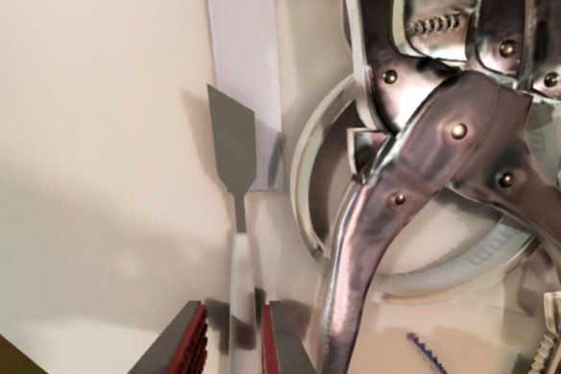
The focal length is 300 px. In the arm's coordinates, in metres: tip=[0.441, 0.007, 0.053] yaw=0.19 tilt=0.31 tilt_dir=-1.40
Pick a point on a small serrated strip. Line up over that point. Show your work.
Small serrated strip: pixel (440, 371)
Going straight down, the gripper lands at: (235, 325)
Error right in the picture ~ 0.090 m
Error up in the picture ~ -0.032 m
Picture right, in the arm's axes = (cos(yaw), sin(yaw)) = (cos(0.19), sin(0.19)) = (0.982, 0.189)
Picture up, in the arm's axes = (-sin(yaw), cos(yaw)) = (-0.189, 0.982)
Move = error right * picture right + error up * picture up = 0.090 * (0.982, 0.189) + (-0.032) * (-0.189, 0.982) = (0.094, -0.014) m
Target = tip + move = (0.441, 0.007) + (0.094, -0.014) = (0.535, -0.007) m
Length of the move = sqrt(0.094**2 + (-0.014)**2) = 0.095 m
Lined up to begin with (within 0.02 m)? 0.095 >= 0.02, so no
